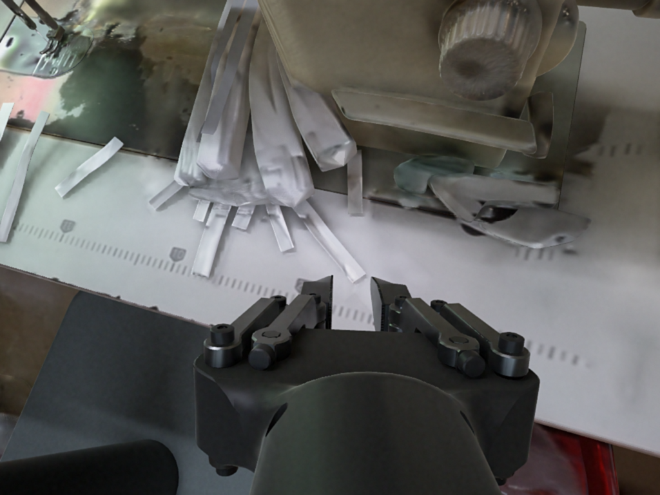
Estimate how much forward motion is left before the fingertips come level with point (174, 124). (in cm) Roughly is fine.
16cm more.
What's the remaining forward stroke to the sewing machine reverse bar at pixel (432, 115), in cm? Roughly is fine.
Something like 3cm.
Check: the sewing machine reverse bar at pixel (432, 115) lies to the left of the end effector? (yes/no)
no
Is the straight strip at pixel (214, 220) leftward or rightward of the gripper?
Left, judging by the image.
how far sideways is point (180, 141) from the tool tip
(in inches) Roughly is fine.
5in left to line up with point (180, 141).
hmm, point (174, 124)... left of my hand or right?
It's left for point (174, 124).
